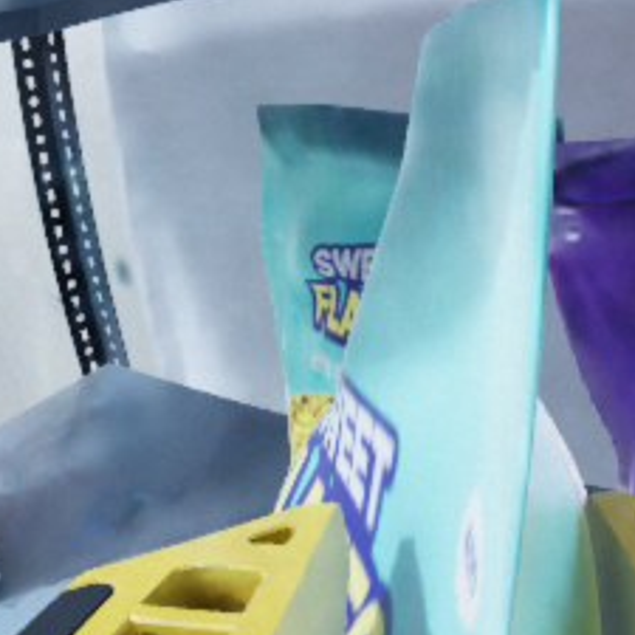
As far as I can tell, the surface at (464, 77) is 9 cm from the camera.
Along the camera's viewing axis, the surface at (464, 71) is 9 cm out.
The surface at (303, 399) appears at a camera distance of 40 cm.
The straight-line distance between the surface at (464, 77) and the surface at (303, 399) is 32 cm.
The surface at (554, 520) has a depth from the camera of 7 cm.
Of the surface at (213, 594) and the surface at (376, 625), the shallower in depth is the surface at (213, 594).
From the viewpoint of this photo, the surface at (167, 613) is 7 cm away.
